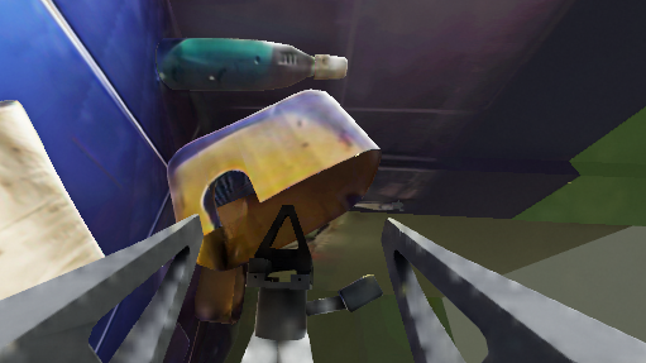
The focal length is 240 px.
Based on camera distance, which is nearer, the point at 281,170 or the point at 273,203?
the point at 281,170

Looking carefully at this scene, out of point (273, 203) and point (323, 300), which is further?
point (273, 203)

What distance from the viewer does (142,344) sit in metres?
0.079

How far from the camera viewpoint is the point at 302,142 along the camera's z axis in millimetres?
194

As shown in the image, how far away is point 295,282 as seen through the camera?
23.9cm

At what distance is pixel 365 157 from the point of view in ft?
0.804

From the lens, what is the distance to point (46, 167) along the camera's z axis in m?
0.162

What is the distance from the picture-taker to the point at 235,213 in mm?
318

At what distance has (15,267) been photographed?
152 mm

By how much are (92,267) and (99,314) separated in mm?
13

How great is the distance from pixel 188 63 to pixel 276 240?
27.4cm

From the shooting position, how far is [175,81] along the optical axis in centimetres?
31.2

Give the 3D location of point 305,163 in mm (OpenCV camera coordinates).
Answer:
(-18, -15, 183)

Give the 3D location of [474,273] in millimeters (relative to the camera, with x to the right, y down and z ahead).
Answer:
(40, 25, 73)

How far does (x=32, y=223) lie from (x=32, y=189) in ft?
0.090

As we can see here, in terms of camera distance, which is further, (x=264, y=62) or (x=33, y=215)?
(x=264, y=62)

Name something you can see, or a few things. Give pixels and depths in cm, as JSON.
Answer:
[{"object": "teal bottle", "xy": [173, 66], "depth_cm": 29.6}, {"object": "yellow basket", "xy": [316, 167], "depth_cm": 18.1}]

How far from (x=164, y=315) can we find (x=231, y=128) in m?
0.157
